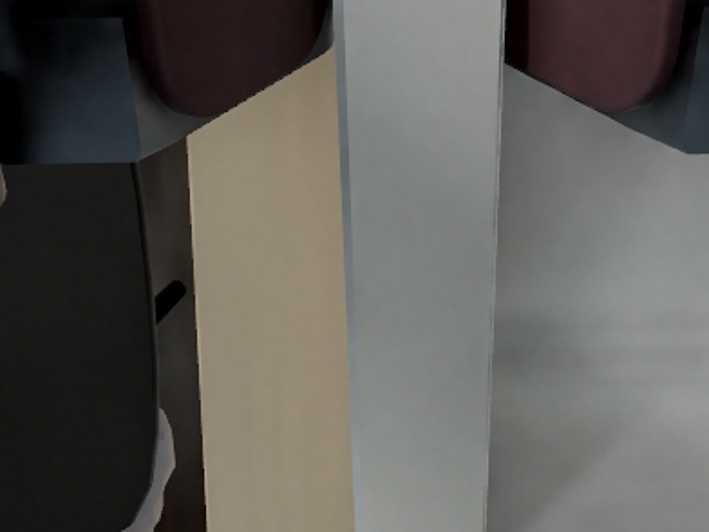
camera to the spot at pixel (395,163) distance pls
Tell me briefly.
Approximately 0.121 m.

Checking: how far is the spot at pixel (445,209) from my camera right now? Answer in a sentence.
It's 0.124 m away.

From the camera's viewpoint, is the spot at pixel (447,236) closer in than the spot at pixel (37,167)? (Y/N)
Y

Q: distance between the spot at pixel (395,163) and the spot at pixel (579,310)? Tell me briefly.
Somewhere around 0.085 m.

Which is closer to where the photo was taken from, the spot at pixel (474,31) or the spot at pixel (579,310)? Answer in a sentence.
The spot at pixel (474,31) is nearer the lens.

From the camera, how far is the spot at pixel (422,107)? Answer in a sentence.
The camera is 0.118 m from the spot at pixel (422,107).

